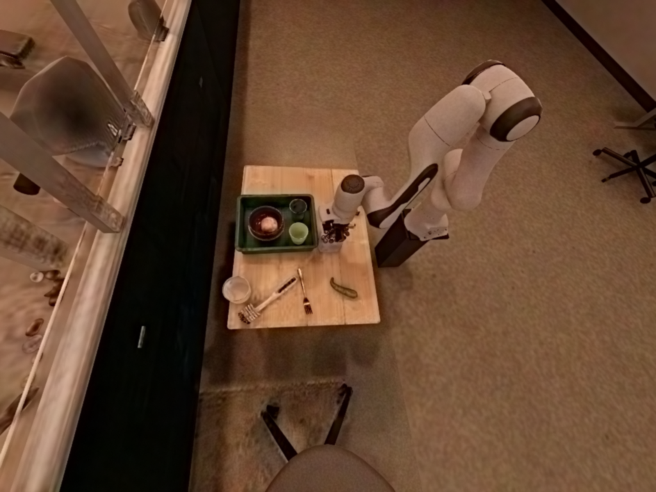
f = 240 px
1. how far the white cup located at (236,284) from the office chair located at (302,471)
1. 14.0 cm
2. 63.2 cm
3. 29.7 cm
2
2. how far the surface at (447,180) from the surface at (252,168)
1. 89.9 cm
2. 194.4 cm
1
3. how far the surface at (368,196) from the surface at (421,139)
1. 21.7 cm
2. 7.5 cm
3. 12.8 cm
1
